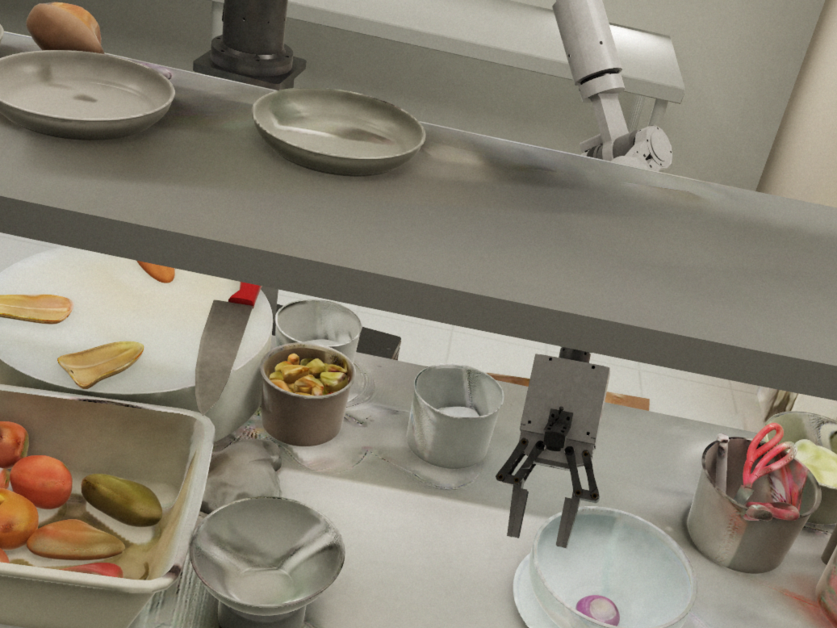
Operator: closest to cam between the brown bowl at (309, 426) and the empty steel bowl at (293, 558)?
Robot: The empty steel bowl.
Operator: Determine the physical width of the empty steel bowl at (293, 558). Answer in inches. Roughly is fine.
Robot: Approximately 6 in.
